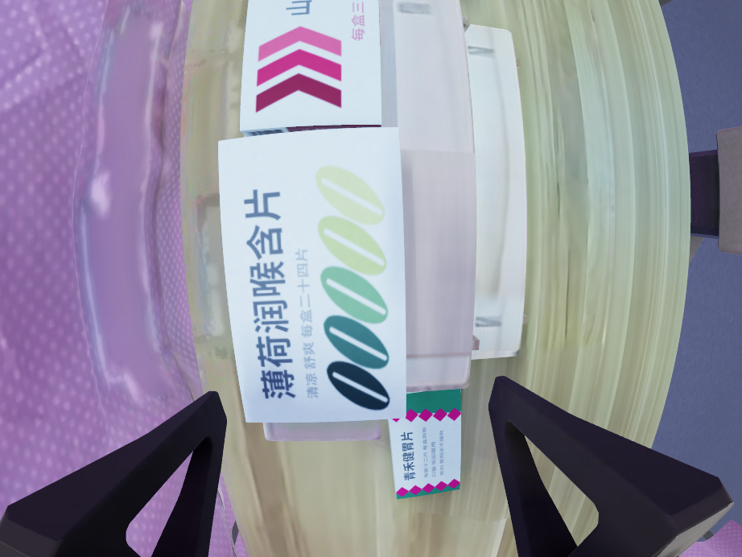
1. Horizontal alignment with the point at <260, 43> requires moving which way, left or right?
left
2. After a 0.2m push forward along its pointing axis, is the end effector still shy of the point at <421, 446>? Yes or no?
no
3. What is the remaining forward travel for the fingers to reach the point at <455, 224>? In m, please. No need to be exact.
0.14m
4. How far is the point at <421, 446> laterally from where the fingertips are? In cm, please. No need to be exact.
right 7cm
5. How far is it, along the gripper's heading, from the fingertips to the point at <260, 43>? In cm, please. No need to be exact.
9cm
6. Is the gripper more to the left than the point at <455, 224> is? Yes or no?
yes
